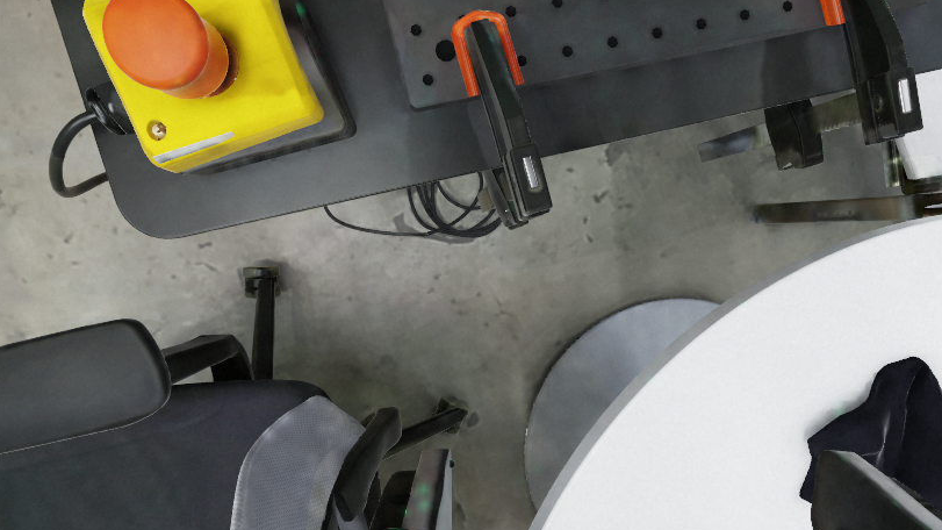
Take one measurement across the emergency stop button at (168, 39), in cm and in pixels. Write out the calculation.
True size ≈ 3.5 cm
Endpoints: (131, 78), (196, 10)
Size in the image = √((196 − 131)² + (78 − 10)²) = 94 px
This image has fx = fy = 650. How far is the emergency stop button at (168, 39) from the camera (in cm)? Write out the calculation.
Depth = focal length × true size ÷ size in the image = 650 × 3.5 ÷ 94 = 24.2 cm
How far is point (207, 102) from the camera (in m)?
0.29
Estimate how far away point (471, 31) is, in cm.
33.0
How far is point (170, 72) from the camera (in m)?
0.24
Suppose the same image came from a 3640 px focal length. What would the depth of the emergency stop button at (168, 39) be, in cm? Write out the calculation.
Depth = focal length × true size ÷ size in the image = 3640 × 3.5 ÷ 94 = 135.5 cm
